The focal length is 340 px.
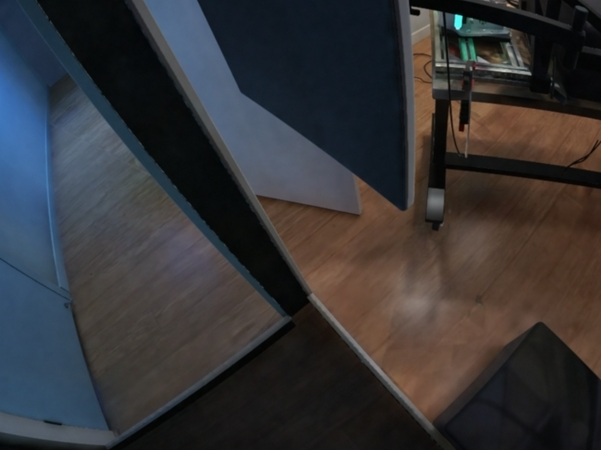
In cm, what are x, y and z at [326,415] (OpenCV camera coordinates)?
(9.3, 66.4, 107.2)

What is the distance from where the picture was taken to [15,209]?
157.4 centimetres

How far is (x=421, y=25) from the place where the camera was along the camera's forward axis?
202.3cm

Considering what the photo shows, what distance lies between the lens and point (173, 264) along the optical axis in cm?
158.0

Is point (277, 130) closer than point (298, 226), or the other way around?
point (277, 130)

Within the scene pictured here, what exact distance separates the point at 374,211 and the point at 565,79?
0.956 meters

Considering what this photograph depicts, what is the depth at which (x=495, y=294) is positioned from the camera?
1136 millimetres

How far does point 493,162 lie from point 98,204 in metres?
2.269

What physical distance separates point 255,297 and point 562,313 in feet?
4.062

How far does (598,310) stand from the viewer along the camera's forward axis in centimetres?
96.1

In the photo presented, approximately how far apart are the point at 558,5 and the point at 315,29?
75.6 centimetres

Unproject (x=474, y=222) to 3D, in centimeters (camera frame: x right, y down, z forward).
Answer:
(72.8, -0.8, 131.1)

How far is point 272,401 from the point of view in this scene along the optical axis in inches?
44.90

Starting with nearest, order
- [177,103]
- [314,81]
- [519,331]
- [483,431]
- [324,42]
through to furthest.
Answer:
[324,42]
[314,81]
[177,103]
[483,431]
[519,331]

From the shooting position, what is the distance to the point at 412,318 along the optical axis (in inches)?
46.56

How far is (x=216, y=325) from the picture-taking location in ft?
4.448

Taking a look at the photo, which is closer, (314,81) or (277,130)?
(314,81)

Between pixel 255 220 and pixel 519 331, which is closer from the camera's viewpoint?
pixel 255 220

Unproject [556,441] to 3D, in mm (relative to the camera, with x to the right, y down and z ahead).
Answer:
(641, 540, 568)

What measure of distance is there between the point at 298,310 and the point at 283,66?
121.6cm

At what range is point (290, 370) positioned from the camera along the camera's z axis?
1.190 metres

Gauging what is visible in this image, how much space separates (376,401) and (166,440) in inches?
33.17

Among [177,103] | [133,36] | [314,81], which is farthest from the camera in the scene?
[177,103]
